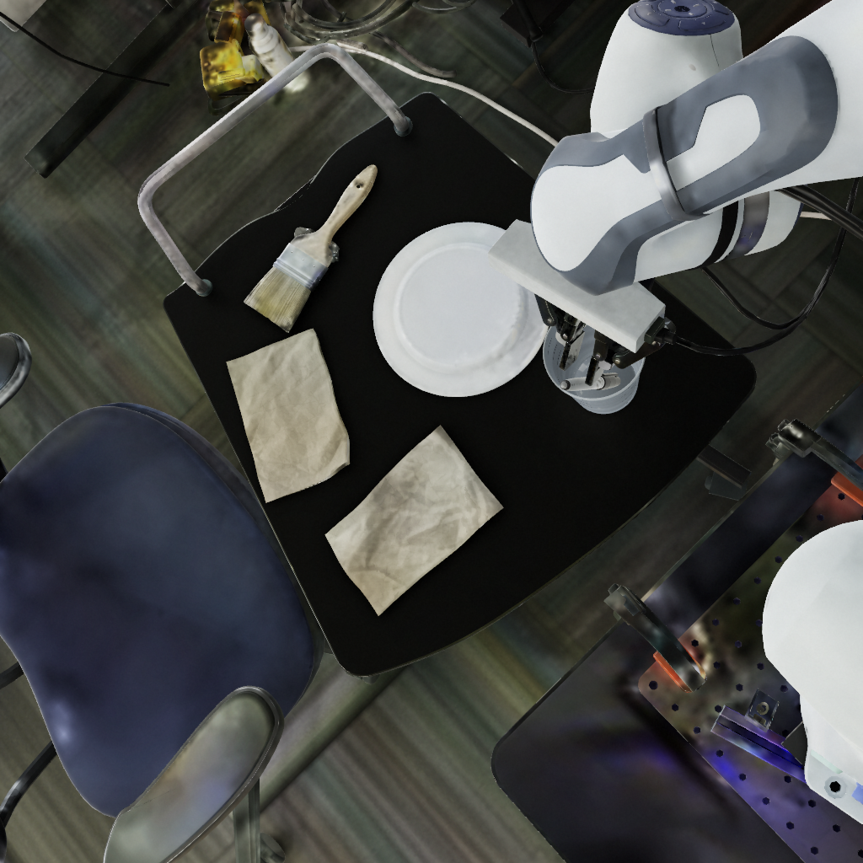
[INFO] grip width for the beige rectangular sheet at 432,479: 10.3 cm
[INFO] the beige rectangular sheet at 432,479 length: 16.4 cm
